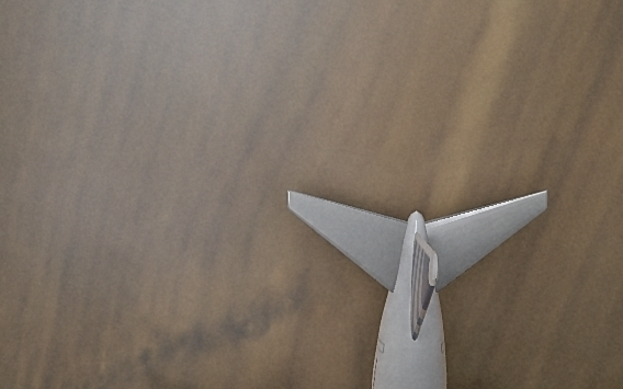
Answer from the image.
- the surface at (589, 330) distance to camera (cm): 22
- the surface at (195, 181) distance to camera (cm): 21
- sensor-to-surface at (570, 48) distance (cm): 20
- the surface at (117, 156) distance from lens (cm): 21
